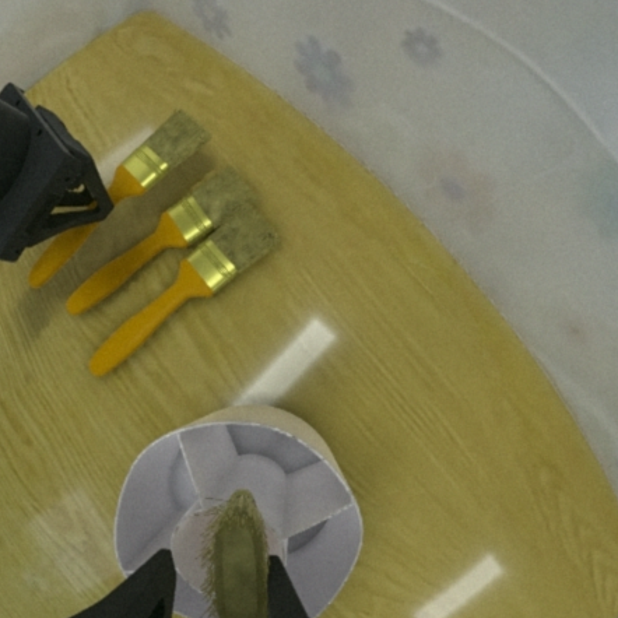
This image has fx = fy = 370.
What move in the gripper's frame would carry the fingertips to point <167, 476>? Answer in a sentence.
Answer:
Move the gripper 5.6 cm to the left, 6.7 cm down and 13.5 cm forward.
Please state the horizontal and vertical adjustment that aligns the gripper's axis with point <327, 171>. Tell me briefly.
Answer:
Move 6.4 cm to the right and 15.1 cm up.
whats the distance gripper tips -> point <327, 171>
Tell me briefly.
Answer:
Point <327, 171> sits 28.3 cm from the gripper's fingertips.
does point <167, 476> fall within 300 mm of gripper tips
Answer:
yep
